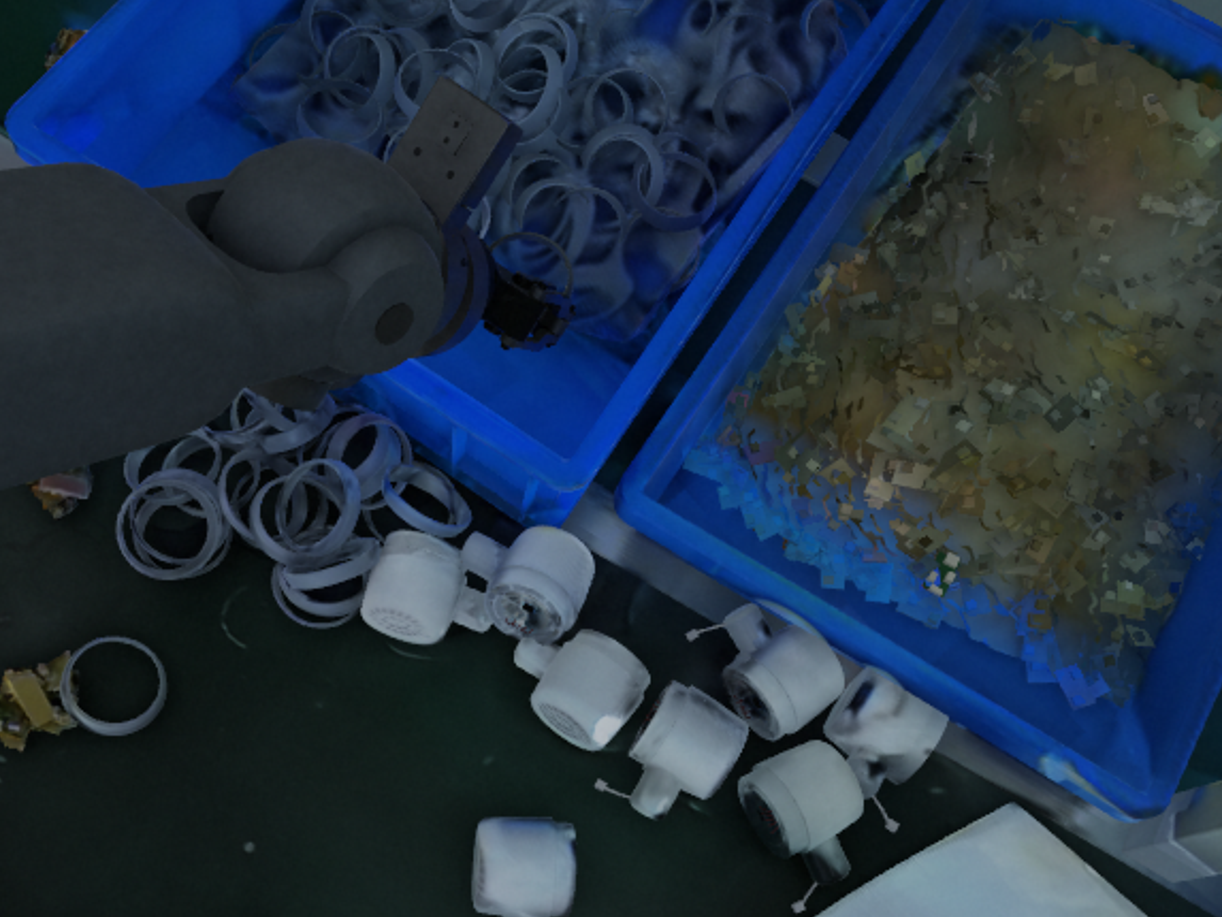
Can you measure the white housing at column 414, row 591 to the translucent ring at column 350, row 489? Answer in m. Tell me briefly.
~0.074 metres
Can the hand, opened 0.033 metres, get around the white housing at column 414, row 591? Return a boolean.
False
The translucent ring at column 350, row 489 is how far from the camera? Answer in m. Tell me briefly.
The depth is 0.774 metres.
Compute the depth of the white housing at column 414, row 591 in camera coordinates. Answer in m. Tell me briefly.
0.769 metres.
